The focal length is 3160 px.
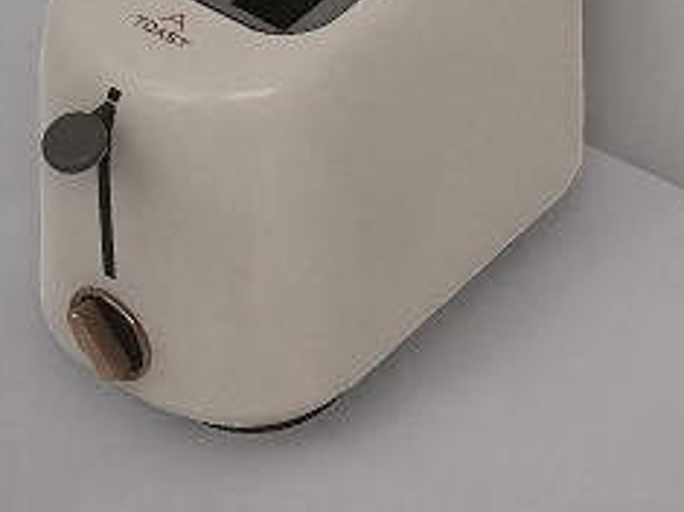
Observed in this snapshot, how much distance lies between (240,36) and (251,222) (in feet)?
0.201

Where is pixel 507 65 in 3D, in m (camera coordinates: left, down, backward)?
(-0.058, -0.066, -1.096)

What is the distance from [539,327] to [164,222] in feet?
0.559

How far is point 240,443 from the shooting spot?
1112mm

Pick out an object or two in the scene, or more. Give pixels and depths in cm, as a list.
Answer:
- cream toaster (283, 164): 102.7 cm

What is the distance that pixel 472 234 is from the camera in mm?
1122

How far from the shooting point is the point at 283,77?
1017 millimetres

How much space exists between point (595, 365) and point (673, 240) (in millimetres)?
71

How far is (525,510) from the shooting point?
108.2cm

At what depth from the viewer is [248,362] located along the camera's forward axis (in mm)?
1073

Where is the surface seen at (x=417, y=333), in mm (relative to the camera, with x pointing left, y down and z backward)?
(-27, 28, -1146)

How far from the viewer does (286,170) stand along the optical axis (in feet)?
3.374

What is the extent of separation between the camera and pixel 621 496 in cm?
108.5

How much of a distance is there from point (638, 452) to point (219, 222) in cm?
17.5

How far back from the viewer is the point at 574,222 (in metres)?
1.183
